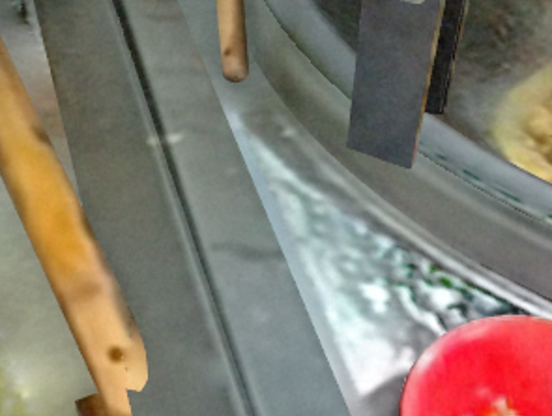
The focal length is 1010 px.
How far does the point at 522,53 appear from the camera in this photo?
1098 mm

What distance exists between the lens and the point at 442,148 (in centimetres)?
63.0

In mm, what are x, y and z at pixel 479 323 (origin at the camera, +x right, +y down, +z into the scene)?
(112, 63, 552)

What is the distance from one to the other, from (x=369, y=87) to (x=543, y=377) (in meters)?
0.300

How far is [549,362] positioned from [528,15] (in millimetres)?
655

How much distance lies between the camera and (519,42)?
110.4 centimetres

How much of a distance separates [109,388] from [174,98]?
23.2cm

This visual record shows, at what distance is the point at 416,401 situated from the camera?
525 mm

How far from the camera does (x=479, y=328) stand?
553 millimetres

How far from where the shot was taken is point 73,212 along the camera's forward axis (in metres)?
0.567

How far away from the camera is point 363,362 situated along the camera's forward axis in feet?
1.910

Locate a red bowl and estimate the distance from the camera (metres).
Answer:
[485,383], 0.560 metres

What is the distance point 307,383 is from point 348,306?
0.105 meters

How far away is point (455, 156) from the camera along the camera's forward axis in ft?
2.053

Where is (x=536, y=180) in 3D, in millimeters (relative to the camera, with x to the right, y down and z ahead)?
(160, -17, 613)
